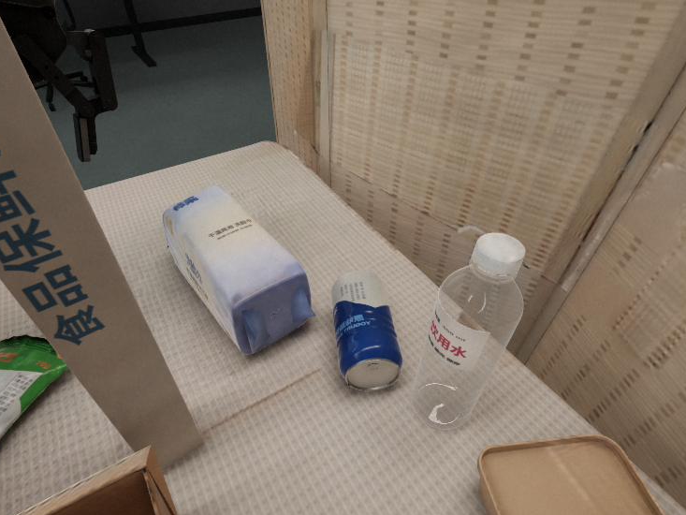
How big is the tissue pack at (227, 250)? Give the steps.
Physical size ≈ 21.4 cm
Endpoints: (188, 197), (288, 333)
Size in pixels = sqrt((288 - 188)^2 + (333 - 197)^2) = 169 px
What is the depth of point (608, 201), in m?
0.598
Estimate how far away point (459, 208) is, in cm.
75.0
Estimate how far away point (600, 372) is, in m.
0.650
